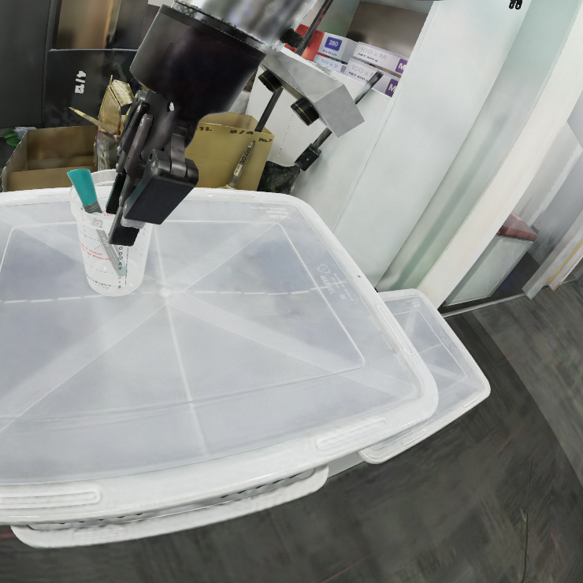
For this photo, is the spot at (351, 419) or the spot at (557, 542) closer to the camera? That would be the spot at (351, 419).
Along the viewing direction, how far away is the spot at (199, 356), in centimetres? Its depth is about 31.4 cm.
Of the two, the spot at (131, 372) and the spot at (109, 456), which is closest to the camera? Closer: the spot at (109, 456)
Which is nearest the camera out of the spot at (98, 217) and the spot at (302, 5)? It's the spot at (302, 5).
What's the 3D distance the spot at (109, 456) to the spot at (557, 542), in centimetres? Best guess: 179.3 cm.
